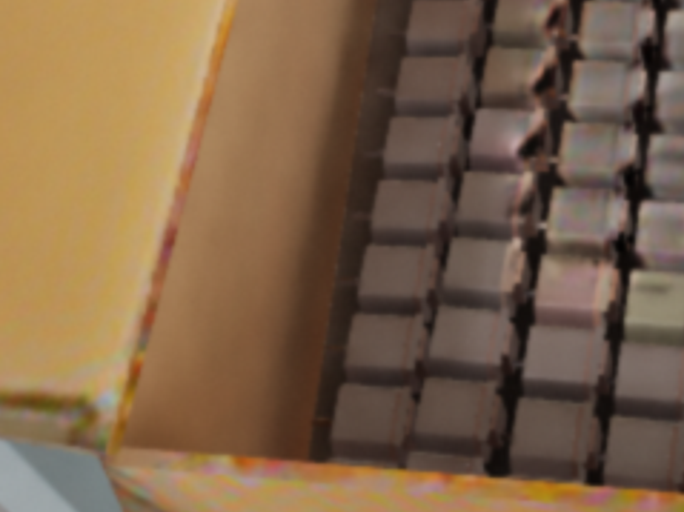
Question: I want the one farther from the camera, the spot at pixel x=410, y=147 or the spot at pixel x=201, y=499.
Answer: spot at pixel x=410, y=147

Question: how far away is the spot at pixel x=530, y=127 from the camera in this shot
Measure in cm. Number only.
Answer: 44.6

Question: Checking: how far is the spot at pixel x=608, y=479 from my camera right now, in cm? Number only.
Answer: 39.6

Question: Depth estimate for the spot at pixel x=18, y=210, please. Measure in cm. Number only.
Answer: 34.9

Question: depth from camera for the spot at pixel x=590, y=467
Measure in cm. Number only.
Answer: 40.8

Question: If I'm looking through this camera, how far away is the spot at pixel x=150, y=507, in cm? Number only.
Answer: 33.3

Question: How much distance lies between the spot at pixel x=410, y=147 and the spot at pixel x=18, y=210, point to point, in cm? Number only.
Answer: 13.3

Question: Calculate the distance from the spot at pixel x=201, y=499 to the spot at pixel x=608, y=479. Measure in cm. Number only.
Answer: 11.2

